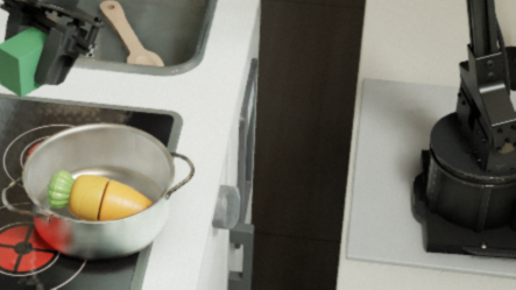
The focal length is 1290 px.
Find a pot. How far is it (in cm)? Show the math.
Location: (154, 174)
Endpoints: (33, 149), (162, 229)
Size in pixels = √((162 - 33)² + (229 - 149)²) = 152 px
Physical size ≈ 12.6 cm
Distance from the camera = focal length · physical size / size in pixels = 1290 · 12.6 / 152 = 106.9 cm
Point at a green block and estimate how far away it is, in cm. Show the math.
Location: (23, 64)
Endpoints: (16, 94), (23, 31)
Size in pixels = √((23 - 16)² + (94 - 31)²) = 63 px
Physical size ≈ 4.9 cm
Distance from the camera = focal length · physical size / size in pixels = 1290 · 4.9 / 63 = 100.3 cm
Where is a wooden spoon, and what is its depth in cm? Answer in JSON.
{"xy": [117, 21], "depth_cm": 138.8}
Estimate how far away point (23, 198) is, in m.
1.089
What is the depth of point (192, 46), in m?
1.367
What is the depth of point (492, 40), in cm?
113.1
